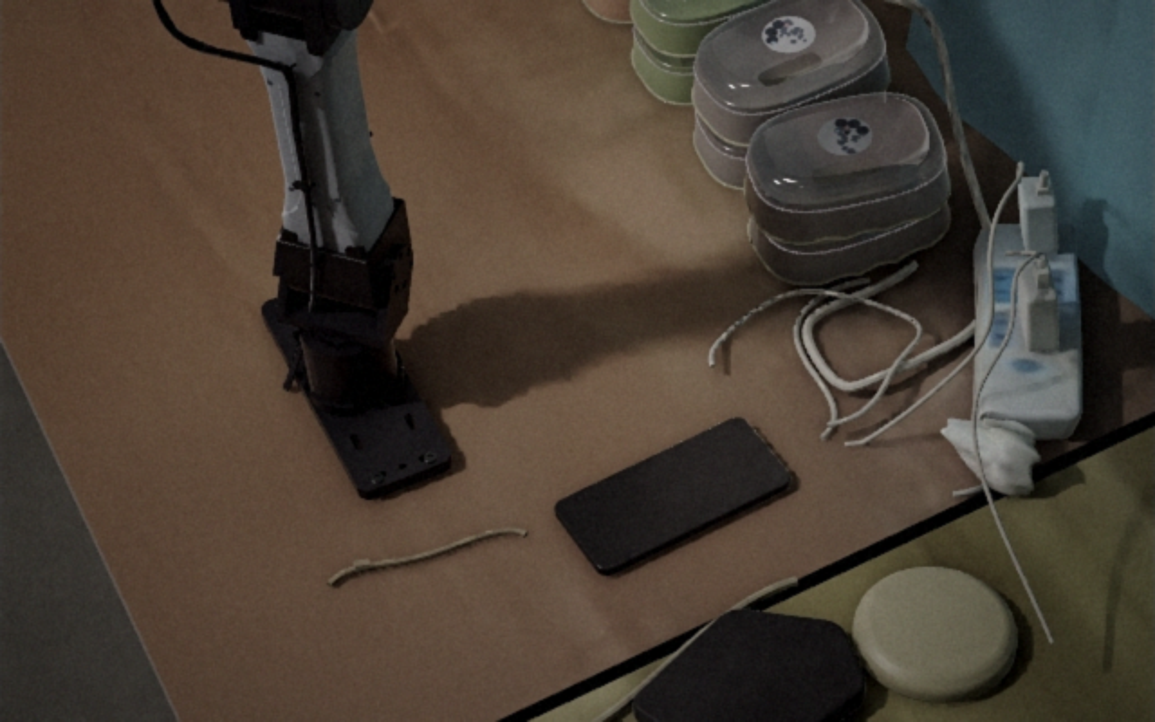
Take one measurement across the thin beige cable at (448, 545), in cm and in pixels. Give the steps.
Actual size ≈ 12.8 cm
Edges: (332, 576), (517, 528)
Size in the image = √((517 − 332)² + (576 − 528)²) = 191 px
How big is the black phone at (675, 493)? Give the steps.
Actual size ≈ 15.0 cm
Edges: (574, 543), (768, 449)
Size in the image = √((768 − 574)² + (543 − 449)²) = 216 px
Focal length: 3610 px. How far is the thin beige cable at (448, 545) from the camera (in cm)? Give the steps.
Distance from the camera = focal length × actual size / size in the image = 3610 × 12.8 / 191 = 241.9 cm
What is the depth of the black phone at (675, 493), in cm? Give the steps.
Distance from the camera = focal length × actual size / size in the image = 3610 × 15.0 / 216 = 250.7 cm
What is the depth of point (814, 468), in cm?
243.8
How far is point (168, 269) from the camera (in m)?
2.614
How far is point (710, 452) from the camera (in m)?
2.444
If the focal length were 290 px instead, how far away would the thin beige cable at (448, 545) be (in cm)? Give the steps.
Distance from the camera = focal length × actual size / size in the image = 290 × 12.8 / 191 = 19.4 cm
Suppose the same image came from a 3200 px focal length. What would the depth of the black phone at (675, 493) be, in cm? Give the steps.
Distance from the camera = focal length × actual size / size in the image = 3200 × 15.0 / 216 = 222.2 cm
